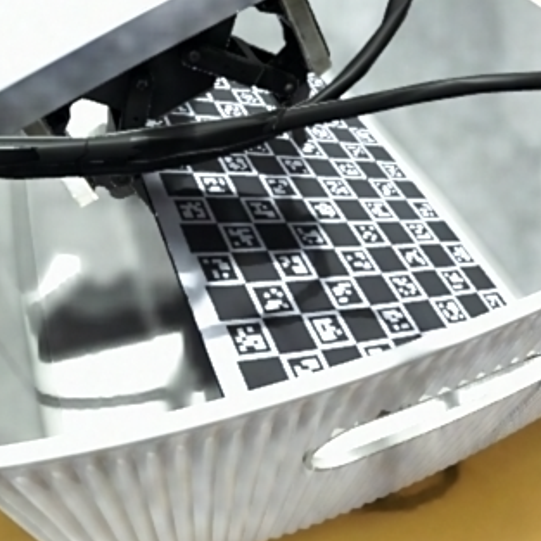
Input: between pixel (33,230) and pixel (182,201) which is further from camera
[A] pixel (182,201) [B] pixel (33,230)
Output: [B]
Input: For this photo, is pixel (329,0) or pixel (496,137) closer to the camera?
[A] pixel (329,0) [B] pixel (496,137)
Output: [B]
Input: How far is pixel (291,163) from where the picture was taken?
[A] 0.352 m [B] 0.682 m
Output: [A]
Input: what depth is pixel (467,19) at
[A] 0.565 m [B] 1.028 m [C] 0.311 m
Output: [C]
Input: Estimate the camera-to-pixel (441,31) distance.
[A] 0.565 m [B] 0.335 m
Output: [B]
